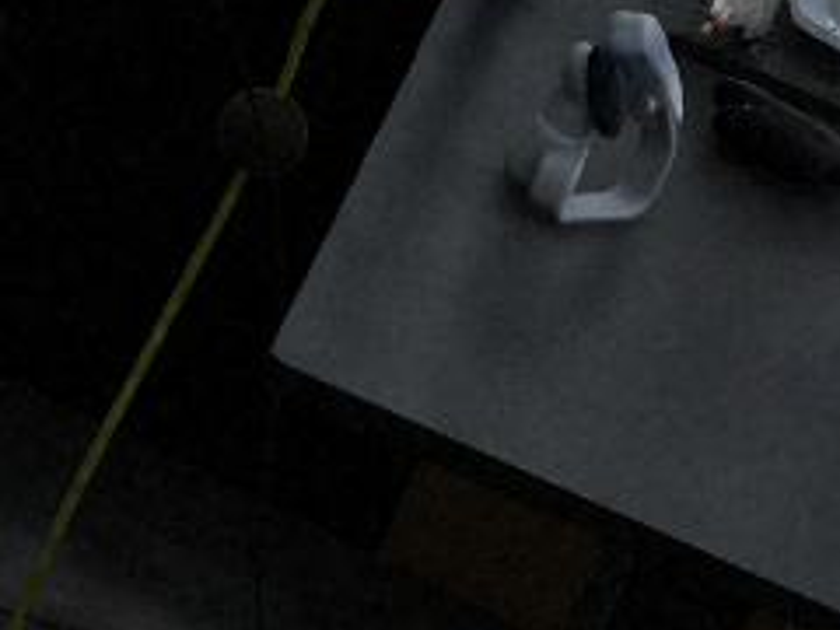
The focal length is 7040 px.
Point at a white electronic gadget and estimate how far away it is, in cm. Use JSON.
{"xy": [607, 92], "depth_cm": 423.4}
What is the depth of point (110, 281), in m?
5.79
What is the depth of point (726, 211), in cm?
440.5
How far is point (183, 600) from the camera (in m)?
5.57
